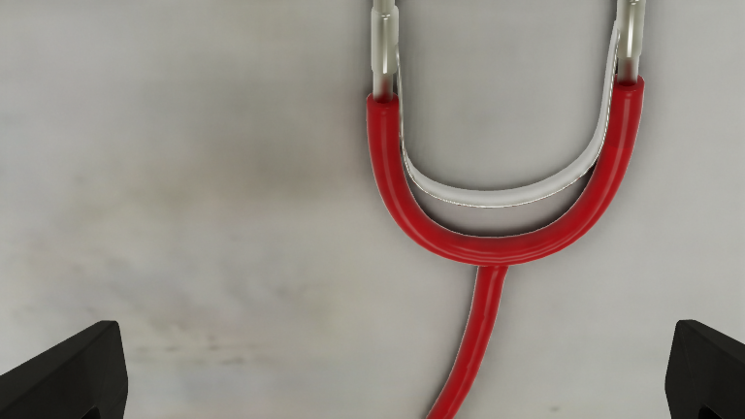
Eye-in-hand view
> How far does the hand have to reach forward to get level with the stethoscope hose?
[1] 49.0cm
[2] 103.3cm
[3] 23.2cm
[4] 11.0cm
4
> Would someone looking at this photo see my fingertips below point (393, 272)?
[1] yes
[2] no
1
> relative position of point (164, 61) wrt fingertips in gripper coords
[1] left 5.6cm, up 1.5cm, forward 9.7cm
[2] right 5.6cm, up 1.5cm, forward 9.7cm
1
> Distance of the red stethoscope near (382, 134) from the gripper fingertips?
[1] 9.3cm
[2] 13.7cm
1
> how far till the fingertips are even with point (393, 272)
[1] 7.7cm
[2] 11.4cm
2
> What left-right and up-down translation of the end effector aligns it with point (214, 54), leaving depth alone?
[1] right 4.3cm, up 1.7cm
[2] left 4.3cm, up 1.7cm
2
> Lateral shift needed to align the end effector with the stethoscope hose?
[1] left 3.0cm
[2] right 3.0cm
2
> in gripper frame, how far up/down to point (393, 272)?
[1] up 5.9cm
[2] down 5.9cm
2
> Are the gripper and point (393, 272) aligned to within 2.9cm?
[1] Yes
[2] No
2
